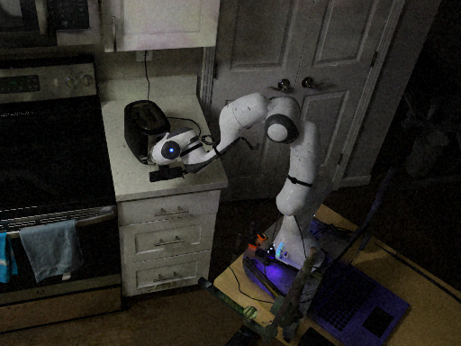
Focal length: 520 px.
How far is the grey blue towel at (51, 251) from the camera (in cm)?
208.0
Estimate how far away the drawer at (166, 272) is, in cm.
264.7
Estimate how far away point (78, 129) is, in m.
2.409
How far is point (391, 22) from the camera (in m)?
2.734
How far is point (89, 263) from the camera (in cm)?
241.2
